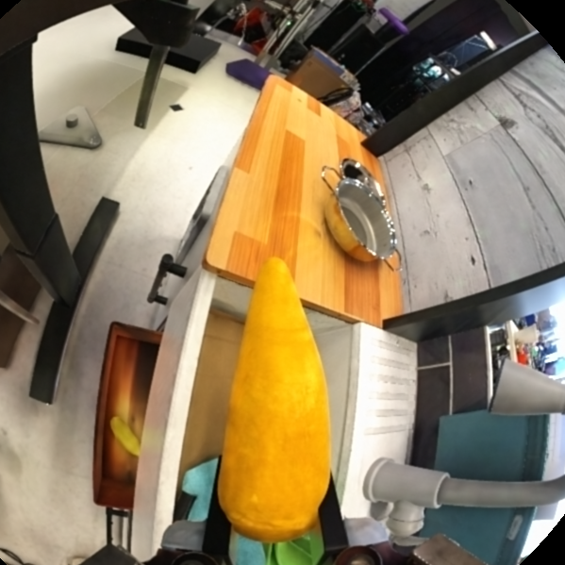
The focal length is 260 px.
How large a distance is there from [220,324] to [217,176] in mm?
220

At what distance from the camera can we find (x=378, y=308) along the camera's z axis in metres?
0.275

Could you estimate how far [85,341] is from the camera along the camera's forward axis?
52.3 centimetres

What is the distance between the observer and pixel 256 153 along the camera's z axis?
24.6cm

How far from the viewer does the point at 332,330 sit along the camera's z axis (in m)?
0.282

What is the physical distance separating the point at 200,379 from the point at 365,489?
7.71 inches

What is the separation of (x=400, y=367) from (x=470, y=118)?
381mm

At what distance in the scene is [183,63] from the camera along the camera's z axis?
103.0 centimetres

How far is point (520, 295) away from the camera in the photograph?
0.158 metres

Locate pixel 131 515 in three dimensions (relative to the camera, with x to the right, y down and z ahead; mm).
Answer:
(-289, 464, 300)

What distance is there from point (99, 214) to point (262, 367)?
0.781 m

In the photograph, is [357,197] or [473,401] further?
[357,197]

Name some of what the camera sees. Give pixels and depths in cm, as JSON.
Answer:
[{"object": "tap lever", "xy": [405, 531], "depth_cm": 13.3}, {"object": "toy carrot", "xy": [275, 434], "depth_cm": 6.1}, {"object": "floor stand", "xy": [80, 124], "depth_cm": 62.8}, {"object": "pot", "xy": [346, 209], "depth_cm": 29.8}, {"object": "grey tap", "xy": [525, 399], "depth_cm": 9.7}, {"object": "purple flat panel", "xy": [247, 75], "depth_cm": 133.6}]

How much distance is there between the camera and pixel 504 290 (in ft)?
0.550

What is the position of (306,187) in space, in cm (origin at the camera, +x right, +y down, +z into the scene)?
(2.7, -10.4, 27.1)

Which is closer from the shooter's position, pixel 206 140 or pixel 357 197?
pixel 357 197

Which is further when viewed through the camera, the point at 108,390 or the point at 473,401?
the point at 108,390

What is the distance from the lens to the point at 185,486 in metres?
0.172
